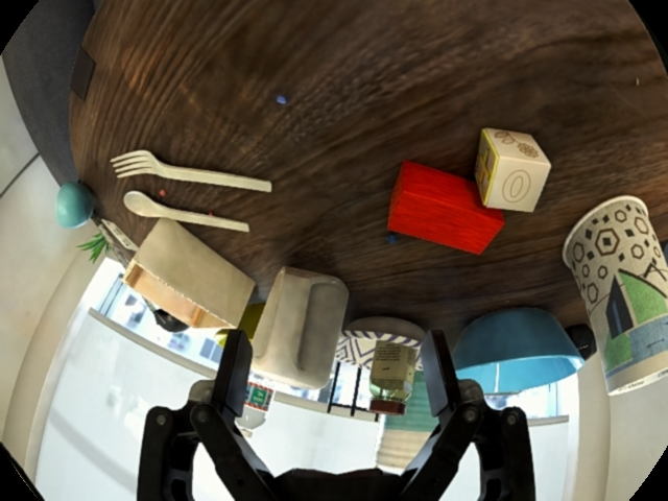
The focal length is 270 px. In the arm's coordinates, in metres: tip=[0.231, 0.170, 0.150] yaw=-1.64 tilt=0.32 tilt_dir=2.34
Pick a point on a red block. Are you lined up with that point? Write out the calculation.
Red block: at (464, 222)
Spot straight below the gripper: (361, 209)
Gap right in the picture ≈ 0.058 m
Gap up in the picture ≈ 0.032 m, after correcting for the viewing angle (in raw pixels, the point is below the landing spot)
Picture right, in the arm's axes = (cos(yaw), sin(yaw)) = (cos(-1.64), sin(-1.64)) = (-0.069, -0.998)
Picture up, in the arm's axes = (-sin(yaw), cos(yaw)) = (0.998, -0.069)
Move = gap right · picture right + gap up · picture up = 0.058 · (-0.069, -0.998) + 0.032 · (0.998, -0.069) = (0.028, -0.060) m
Target = tip + move = (0.231, 0.170) + (0.028, -0.060) = (0.259, 0.110) m
Distance to move = √(0.028² + (-0.060)²) = 0.066 m
Lined up (within 0.02 m)? 0.066 ≥ 0.02, so no
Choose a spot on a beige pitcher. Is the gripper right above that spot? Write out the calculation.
Beige pitcher: at (287, 326)
Spot straight below the gripper: (361, 209)
Gap right in the picture ≈ -0.040 m
Gap up in the picture ≈ -0.063 m
Picture right, in the arm's axes = (cos(yaw), sin(yaw)) = (cos(-1.64), sin(-1.64)) = (-0.069, -0.998)
Picture up, in the arm's axes = (-sin(yaw), cos(yaw)) = (0.998, -0.069)
Move = gap right · picture right + gap up · picture up = -0.040 · (-0.069, -0.998) + (-0.063) · (0.998, -0.069) = (-0.060, 0.044) m
Target = tip + move = (0.231, 0.170) + (-0.060, 0.044) = (0.171, 0.214) m
Distance to move = √((-0.060)² + 0.044²) = 0.074 m
Lined up (within 0.02 m)? 0.074 ≥ 0.02, so no
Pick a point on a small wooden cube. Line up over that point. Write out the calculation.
Small wooden cube: at (505, 170)
Spot straight below the gripper: (361, 209)
Gap right in the picture ≈ 0.065 m
Gap up in the picture ≈ 0.069 m
Picture right, in the arm's axes = (cos(yaw), sin(yaw)) = (cos(-1.64), sin(-1.64)) = (-0.069, -0.998)
Picture up, in the arm's axes = (-sin(yaw), cos(yaw)) = (0.998, -0.069)
Move = gap right · picture right + gap up · picture up = 0.065 · (-0.069, -0.998) + 0.069 · (0.998, -0.069) = (0.064, -0.070) m
Target = tip + move = (0.231, 0.170) + (0.064, -0.070) = (0.295, 0.100) m
Distance to move = √(0.064² + (-0.070)²) = 0.095 m
Already lined up (within 0.02 m)? 0.095 ≥ 0.02, so no
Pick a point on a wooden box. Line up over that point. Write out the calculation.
Wooden box: at (158, 266)
Spot straight below the gripper: (361, 209)
Gap right in the picture ≈ -0.179 m
Gap up in the picture ≈ -0.054 m
Picture right, in the arm's axes = (cos(yaw), sin(yaw)) = (cos(-1.64), sin(-1.64)) = (-0.069, -0.998)
Picture up, in the arm's axes = (-sin(yaw), cos(yaw)) = (0.998, -0.069)
Move = gap right · picture right + gap up · picture up = -0.179 · (-0.069, -0.998) + (-0.054) · (0.998, -0.069) = (-0.042, 0.182) m
Target = tip + move = (0.231, 0.170) + (-0.042, 0.182) = (0.189, 0.352) m
Distance to move = √((-0.042)² + 0.182²) = 0.187 m
Already lined up (within 0.02 m)? 0.187 ≥ 0.02, so no
